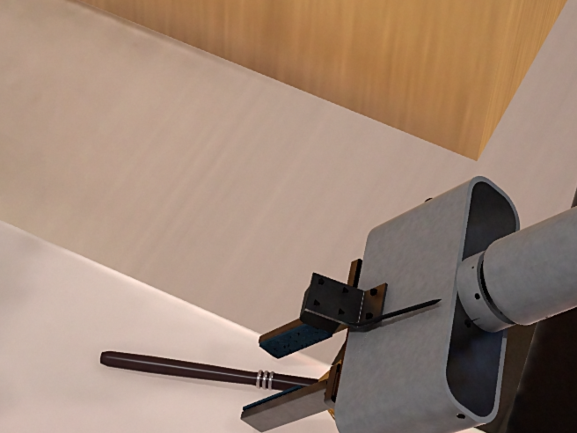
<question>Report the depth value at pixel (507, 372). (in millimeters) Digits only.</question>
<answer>1813</answer>
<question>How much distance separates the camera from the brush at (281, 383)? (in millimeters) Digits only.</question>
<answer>1069</answer>
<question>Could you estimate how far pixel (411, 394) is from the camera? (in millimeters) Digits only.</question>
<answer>910</answer>
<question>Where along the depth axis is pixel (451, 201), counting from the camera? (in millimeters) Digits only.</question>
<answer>979</answer>
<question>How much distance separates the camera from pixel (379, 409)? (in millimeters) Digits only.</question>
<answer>927</answer>
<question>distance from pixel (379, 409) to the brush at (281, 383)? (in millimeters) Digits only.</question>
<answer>153</answer>
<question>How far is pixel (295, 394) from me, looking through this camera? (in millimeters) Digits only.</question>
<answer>1015</answer>
